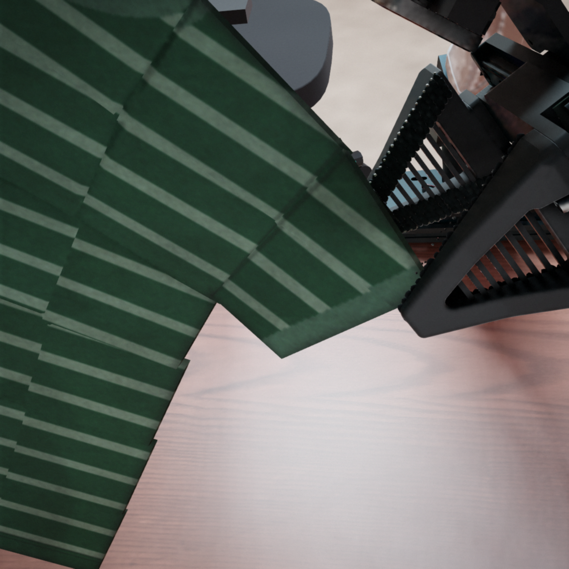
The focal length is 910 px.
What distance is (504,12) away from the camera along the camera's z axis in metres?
0.652

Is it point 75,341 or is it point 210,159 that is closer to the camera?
point 210,159

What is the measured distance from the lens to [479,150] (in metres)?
0.409

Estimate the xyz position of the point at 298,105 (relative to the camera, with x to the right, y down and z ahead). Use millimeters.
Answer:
(5, -68, 349)

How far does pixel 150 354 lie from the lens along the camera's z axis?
47.2 cm

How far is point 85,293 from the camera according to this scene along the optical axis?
448 mm

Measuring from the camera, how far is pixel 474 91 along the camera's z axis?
74.0 cm

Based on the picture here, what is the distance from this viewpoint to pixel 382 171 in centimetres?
40.2

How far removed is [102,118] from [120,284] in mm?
96

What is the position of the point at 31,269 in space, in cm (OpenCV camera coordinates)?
(-12.2, -0.7, 44.0)

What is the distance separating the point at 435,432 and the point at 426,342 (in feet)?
0.337

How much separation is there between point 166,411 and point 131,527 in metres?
0.115

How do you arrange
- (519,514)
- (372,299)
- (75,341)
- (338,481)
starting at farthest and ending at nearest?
(338,481) → (519,514) → (75,341) → (372,299)

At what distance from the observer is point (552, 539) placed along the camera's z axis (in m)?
0.630

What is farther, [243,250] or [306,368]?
[306,368]

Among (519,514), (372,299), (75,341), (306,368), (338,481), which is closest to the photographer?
(372,299)

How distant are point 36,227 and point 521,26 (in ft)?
0.755

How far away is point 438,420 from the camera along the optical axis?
725mm

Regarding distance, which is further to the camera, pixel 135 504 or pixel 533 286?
pixel 135 504

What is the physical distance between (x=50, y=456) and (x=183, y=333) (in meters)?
0.133

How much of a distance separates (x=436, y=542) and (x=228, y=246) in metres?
0.330

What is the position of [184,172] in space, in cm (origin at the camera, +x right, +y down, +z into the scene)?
(-4.2, -4.7, 38.5)

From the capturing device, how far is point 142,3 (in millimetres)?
333
